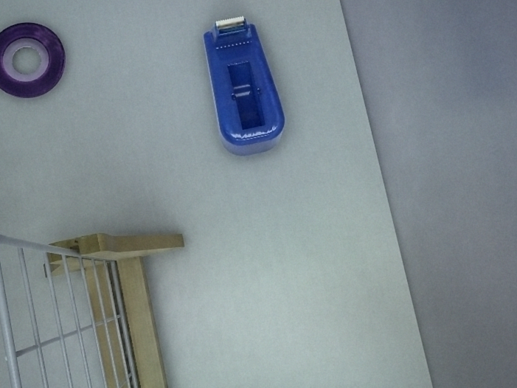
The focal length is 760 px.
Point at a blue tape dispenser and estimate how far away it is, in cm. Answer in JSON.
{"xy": [248, 99], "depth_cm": 70.1}
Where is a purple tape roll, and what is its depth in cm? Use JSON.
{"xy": [15, 35], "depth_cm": 69.3}
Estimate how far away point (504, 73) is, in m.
0.395
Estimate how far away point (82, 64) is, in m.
0.701
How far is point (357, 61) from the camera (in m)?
0.714
